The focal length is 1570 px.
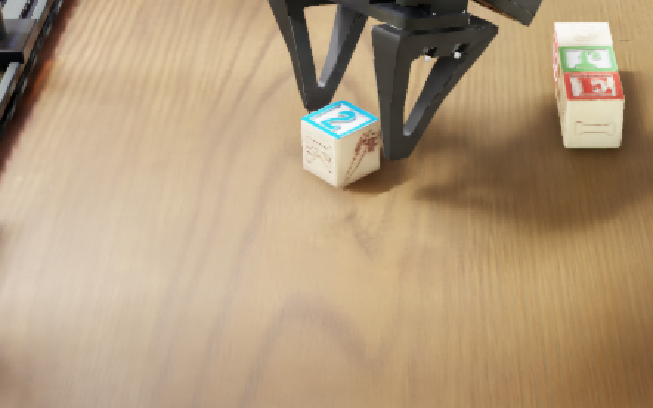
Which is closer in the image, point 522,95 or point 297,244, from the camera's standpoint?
point 297,244

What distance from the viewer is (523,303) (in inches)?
28.54

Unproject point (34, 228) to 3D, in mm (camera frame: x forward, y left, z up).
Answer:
(793, 147, -12)

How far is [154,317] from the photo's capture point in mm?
727

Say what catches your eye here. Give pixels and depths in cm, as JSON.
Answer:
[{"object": "letter block", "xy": [603, 105], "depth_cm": 82.2}]

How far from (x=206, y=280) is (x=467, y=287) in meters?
0.124

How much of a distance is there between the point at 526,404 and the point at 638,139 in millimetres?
229

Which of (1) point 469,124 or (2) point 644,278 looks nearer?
(2) point 644,278

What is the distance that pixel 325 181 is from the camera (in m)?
0.819

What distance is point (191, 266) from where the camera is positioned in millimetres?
759

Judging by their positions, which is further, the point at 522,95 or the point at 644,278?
the point at 522,95

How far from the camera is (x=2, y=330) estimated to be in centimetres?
72.3

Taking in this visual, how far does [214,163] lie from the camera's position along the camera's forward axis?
839mm

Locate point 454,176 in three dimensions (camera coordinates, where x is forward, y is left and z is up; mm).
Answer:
(819, -67, 14)

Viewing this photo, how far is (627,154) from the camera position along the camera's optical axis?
831 millimetres

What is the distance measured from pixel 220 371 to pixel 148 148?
19.9 cm

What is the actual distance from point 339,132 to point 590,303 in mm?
163

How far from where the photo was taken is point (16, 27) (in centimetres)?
92.7
